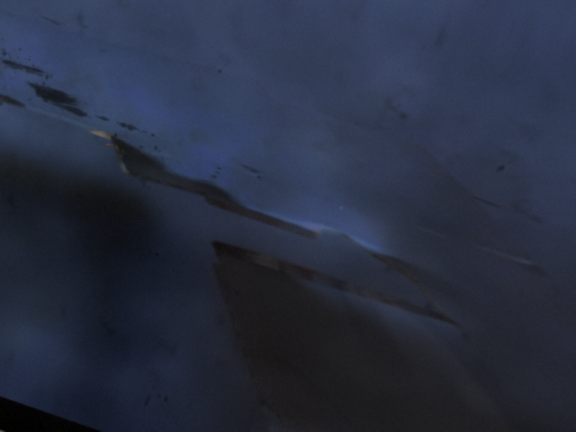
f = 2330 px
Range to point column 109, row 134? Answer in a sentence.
The camera is 4.31 metres from point column 109, row 134.
